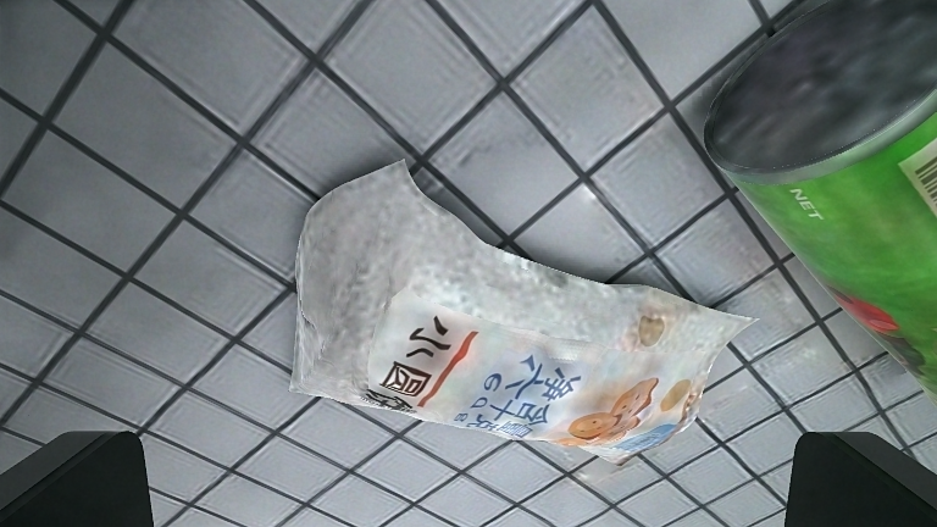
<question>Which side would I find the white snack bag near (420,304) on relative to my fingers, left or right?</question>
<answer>Left</answer>
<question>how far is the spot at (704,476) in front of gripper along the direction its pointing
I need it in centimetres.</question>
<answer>Approximately 20.6 centimeters</answer>
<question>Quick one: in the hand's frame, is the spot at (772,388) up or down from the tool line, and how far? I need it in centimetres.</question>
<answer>7.3 centimeters down</answer>
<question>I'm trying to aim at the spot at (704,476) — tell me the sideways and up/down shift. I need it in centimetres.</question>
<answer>14.1 centimeters right, 14.0 centimeters down</answer>
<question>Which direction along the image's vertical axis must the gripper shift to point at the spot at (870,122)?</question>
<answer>Up</answer>
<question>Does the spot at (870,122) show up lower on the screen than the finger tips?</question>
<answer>No</answer>
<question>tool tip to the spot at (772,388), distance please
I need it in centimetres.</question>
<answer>Approximately 25.2 centimeters</answer>
